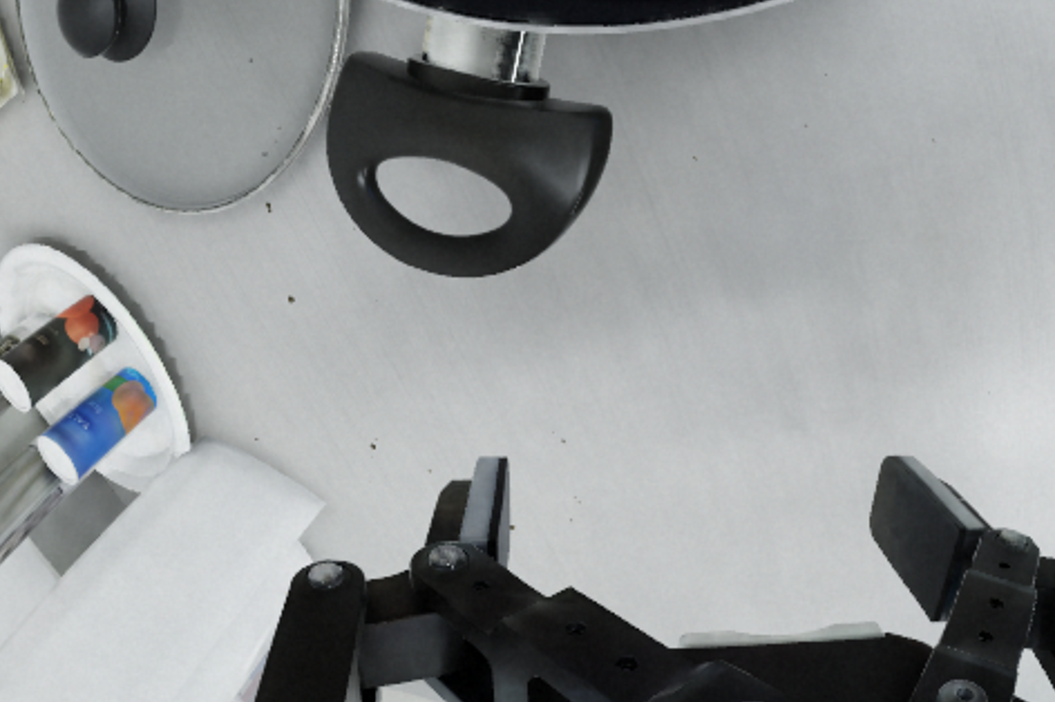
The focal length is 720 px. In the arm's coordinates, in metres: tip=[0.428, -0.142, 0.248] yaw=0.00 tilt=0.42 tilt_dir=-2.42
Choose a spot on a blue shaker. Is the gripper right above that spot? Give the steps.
Blue shaker: pixel (92, 419)
Where the gripper would land: (745, 236)
Offset right in the picture ~ -0.392 m
Offset up in the picture ~ -0.152 m
Picture right, in the arm's axes = (cos(yaw), sin(yaw)) = (cos(0.00), sin(0.00)) = (1.000, 0.000)
Picture up, in the arm's axes = (-sin(yaw), cos(yaw)) = (0.000, 1.000)
Move = offset right * picture right + offset up * picture up = -0.392 * (1.000, 0.000) + (-0.152) * (0.000, 1.000) = (-0.392, -0.152) m
New position = tip + move = (0.428, -0.142) + (-0.392, -0.152) = (0.036, -0.294) m
Distance to move = sqrt((-0.392)**2 + (-0.152)**2) = 0.420 m
Lined up (within 0.02 m)? 0.420 >= 0.02, so no
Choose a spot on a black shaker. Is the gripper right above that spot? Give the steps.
Black shaker: pixel (88, 323)
Where the gripper would land: (745, 236)
Offset right in the picture ~ -0.407 m
Offset up in the picture ~ -0.097 m
Picture right, in the arm's axes = (cos(yaw), sin(yaw)) = (cos(0.00), sin(0.00)) = (1.000, 0.000)
Picture up, in the arm's axes = (-sin(yaw), cos(yaw)) = (0.000, 1.000)
Move = offset right * picture right + offset up * picture up = -0.407 * (1.000, 0.000) + (-0.097) * (0.000, 1.000) = (-0.407, -0.097) m
New position = tip + move = (0.428, -0.142) + (-0.407, -0.097) = (0.021, -0.239) m
Distance to move = sqrt((-0.407)**2 + (-0.097)**2) = 0.418 m
Lined up (within 0.02 m)? 0.418 >= 0.02, so no
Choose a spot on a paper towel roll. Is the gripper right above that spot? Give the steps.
Paper towel roll: pixel (188, 602)
Where the gripper would land: (745, 236)
Offset right in the picture ~ -0.273 m
Offset up in the picture ~ -0.217 m
Picture right, in the arm's axes = (cos(yaw), sin(yaw)) = (cos(0.00), sin(0.00)) = (1.000, 0.000)
Picture up, in the arm's axes = (-sin(yaw), cos(yaw)) = (0.000, 1.000)
Move = offset right * picture right + offset up * picture up = -0.273 * (1.000, 0.000) + (-0.217) * (0.000, 1.000) = (-0.273, -0.217) m
New position = tip + move = (0.428, -0.142) + (-0.273, -0.217) = (0.155, -0.359) m
Distance to move = sqrt((-0.273)**2 + (-0.217)**2) = 0.349 m
Lined up (within 0.02 m)? 0.349 >= 0.02, so no
